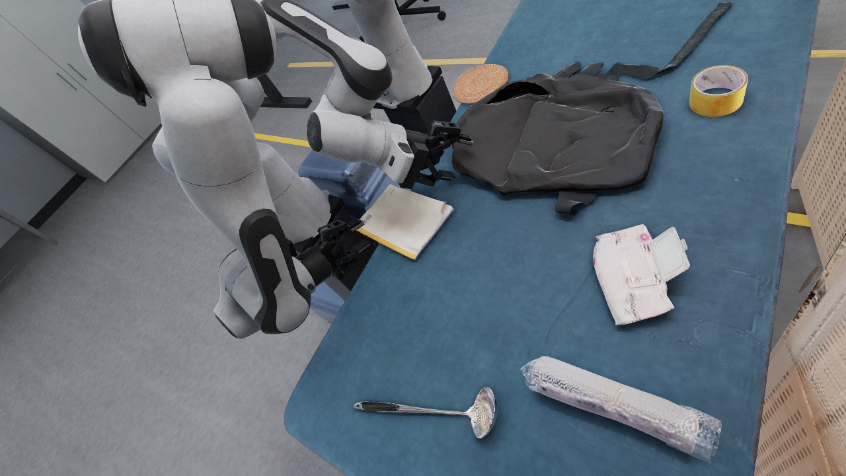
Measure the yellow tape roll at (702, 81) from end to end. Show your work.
Actual span ≈ 10.3 cm
Edges: (715, 116), (721, 64)
Apparent span = √((721 − 715)² + (116 − 64)²) = 52 px
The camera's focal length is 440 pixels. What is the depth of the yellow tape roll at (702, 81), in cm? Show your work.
Distance from the camera = focal length × actual span / apparent span = 440 × 10.3 / 52 = 87.2 cm
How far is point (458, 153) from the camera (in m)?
0.982
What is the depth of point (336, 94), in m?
0.821
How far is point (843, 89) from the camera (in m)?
1.135
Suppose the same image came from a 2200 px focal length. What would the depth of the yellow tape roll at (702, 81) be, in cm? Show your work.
Distance from the camera = focal length × actual span / apparent span = 2200 × 10.3 / 52 = 435.8 cm
